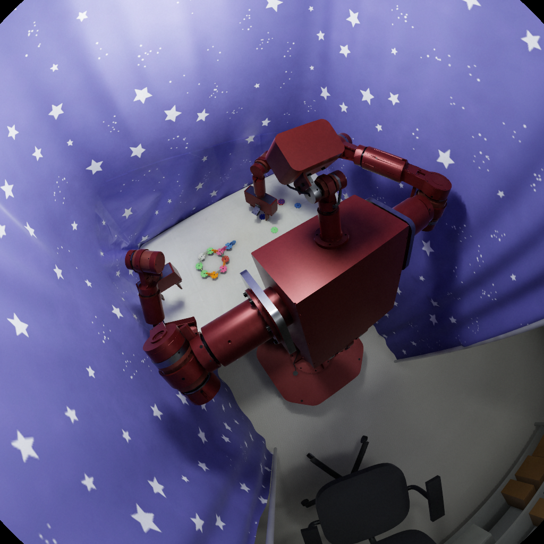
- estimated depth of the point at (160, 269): 0.635 m
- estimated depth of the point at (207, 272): 1.015 m
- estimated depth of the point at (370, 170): 0.656 m
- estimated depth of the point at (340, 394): 1.494 m
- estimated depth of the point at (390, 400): 1.452 m
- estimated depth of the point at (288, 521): 1.124 m
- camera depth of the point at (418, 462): 1.237 m
